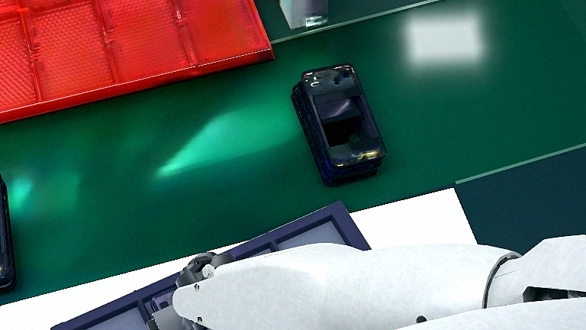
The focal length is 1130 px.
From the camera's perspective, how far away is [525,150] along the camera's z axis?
1.480m

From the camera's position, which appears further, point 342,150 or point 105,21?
point 105,21

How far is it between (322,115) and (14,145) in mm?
406

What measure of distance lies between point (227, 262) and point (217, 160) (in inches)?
16.40

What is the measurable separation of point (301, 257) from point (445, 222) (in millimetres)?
481

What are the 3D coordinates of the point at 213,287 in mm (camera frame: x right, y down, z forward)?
(-72, 111, 1019)

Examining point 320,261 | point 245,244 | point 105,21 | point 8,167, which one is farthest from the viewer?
point 105,21

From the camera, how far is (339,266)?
94.8cm

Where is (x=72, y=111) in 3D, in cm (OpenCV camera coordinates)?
(-29.6, -7.1, 151.7)

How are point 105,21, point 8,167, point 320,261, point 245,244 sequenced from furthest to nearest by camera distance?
point 105,21, point 8,167, point 245,244, point 320,261

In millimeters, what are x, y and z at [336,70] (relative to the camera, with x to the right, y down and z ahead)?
(59, -126, 1509)

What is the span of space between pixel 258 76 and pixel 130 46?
0.183 meters

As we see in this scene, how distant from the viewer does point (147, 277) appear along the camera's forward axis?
136.8 cm

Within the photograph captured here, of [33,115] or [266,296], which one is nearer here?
[266,296]

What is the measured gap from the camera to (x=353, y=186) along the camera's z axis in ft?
4.751

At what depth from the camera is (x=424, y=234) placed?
1.402m

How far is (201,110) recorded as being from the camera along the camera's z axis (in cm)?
151.8

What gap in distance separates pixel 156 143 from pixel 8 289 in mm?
274

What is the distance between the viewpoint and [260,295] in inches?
38.73

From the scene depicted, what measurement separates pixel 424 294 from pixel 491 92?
0.711 m

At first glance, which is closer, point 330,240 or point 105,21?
point 330,240

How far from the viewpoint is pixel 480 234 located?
4.602 feet

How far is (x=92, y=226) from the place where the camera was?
1415mm
